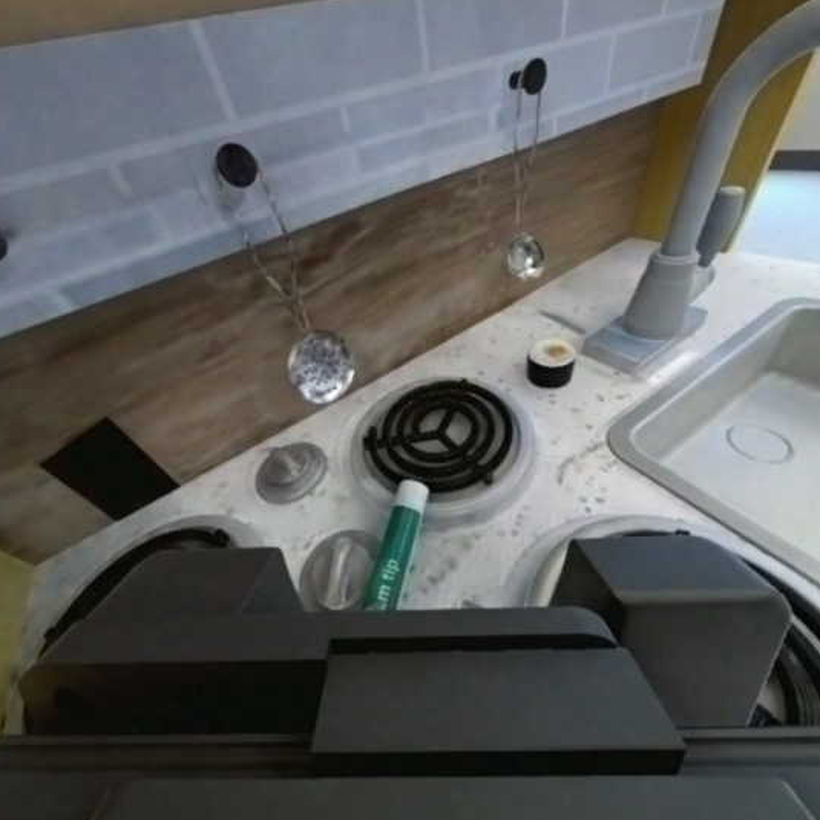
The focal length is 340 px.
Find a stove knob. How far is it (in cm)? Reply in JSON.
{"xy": [350, 570], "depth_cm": 18.8}
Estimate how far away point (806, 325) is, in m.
0.293
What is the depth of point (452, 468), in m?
0.215
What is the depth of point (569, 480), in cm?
21.5
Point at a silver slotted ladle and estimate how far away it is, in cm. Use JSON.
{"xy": [314, 334], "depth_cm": 23.0}
